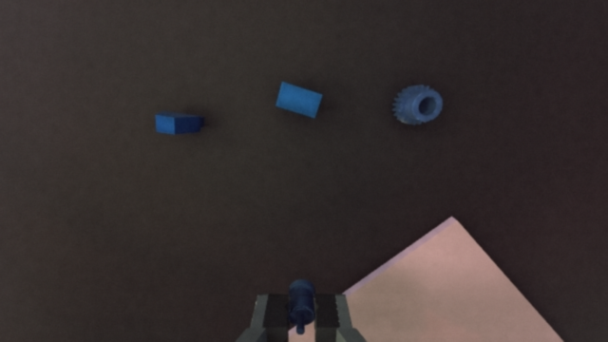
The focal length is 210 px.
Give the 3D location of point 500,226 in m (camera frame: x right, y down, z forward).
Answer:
(0.148, 0.042, 0.160)

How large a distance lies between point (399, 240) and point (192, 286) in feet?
0.58

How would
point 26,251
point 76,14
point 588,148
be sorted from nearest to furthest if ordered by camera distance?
point 76,14 < point 588,148 < point 26,251

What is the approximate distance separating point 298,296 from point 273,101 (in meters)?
0.11

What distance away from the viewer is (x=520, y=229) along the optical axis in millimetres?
161

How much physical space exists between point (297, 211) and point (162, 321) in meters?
0.17

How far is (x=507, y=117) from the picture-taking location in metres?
0.13

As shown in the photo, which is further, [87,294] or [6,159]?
[87,294]

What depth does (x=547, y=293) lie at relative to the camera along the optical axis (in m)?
0.18

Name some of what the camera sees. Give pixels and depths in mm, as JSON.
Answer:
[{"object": "small blue toothed cylinder", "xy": [409, 104], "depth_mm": 116}, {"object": "blue stepped cylinder", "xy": [300, 296], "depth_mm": 101}, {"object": "blue small block", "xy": [162, 122], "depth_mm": 111}]

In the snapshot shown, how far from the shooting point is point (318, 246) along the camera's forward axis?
16.7cm

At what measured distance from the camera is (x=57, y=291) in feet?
0.60

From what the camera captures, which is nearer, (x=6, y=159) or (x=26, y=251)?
(x=6, y=159)

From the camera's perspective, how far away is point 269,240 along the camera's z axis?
16.6 cm

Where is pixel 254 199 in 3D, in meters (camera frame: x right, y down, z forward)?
(-0.036, 0.021, 0.154)

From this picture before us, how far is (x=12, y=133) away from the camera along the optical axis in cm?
13.9

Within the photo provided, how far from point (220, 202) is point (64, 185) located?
0.365 ft

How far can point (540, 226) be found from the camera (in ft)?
0.52
